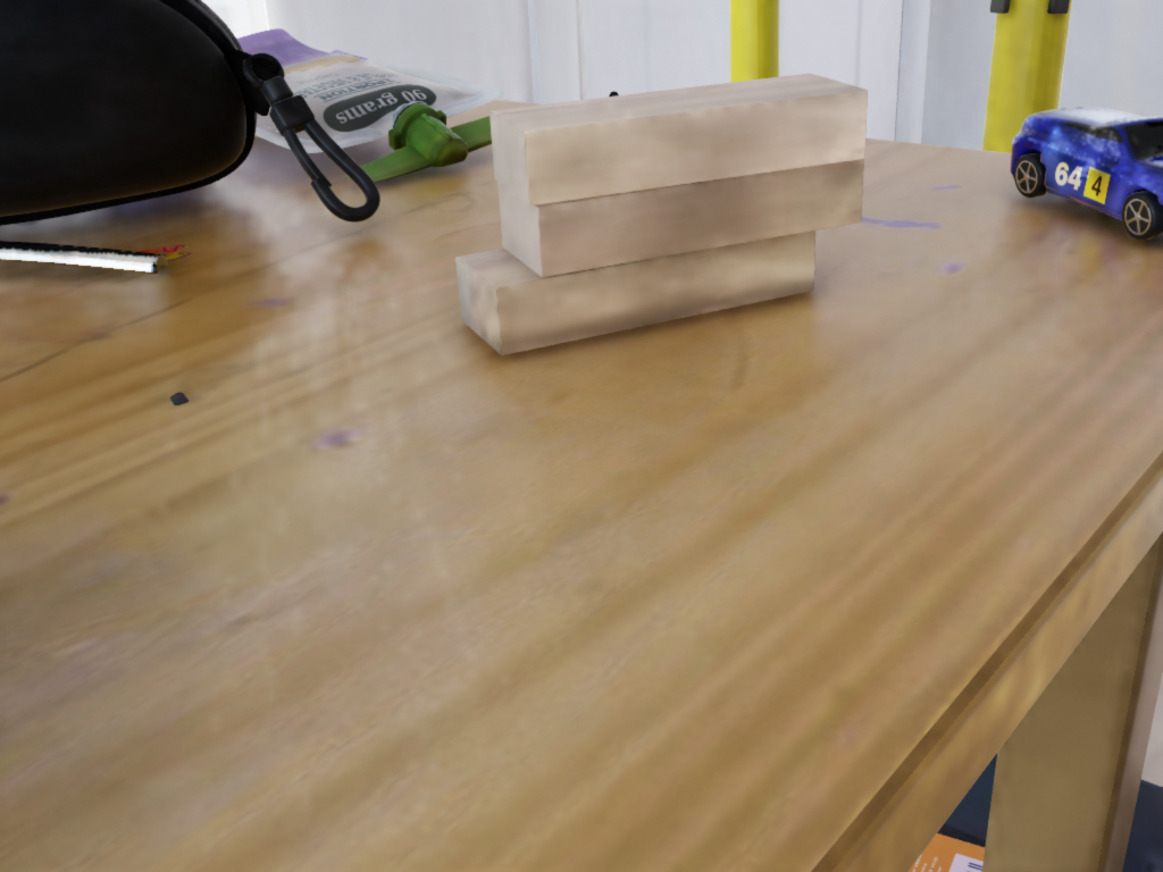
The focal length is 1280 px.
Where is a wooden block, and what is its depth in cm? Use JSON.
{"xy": [668, 293], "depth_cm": 27.2}
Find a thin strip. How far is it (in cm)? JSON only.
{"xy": [142, 262], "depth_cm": 32.3}
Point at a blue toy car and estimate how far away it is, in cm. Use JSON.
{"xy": [1127, 154], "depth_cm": 31.4}
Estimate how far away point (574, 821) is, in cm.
13.8
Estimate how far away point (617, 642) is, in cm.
16.8
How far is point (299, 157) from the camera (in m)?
0.349
